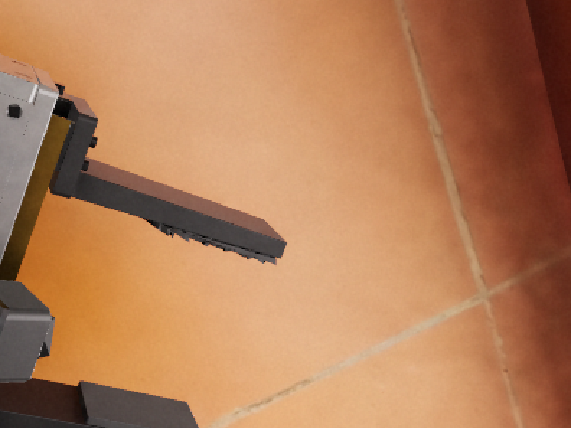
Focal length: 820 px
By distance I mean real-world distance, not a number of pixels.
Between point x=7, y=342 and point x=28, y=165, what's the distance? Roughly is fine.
About 0.05 meters.

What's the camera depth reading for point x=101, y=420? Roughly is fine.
Its depth is about 0.29 meters.

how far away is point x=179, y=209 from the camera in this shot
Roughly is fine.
Maybe 0.28 meters.

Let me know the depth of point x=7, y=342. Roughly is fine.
The camera is 0.23 meters from point x=7, y=342.

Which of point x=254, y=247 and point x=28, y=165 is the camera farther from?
Farther: point x=254, y=247

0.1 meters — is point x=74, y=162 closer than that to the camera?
No.

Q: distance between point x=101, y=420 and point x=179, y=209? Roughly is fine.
I'd say 0.08 meters.

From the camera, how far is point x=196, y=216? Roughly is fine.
Estimated at 0.28 meters.

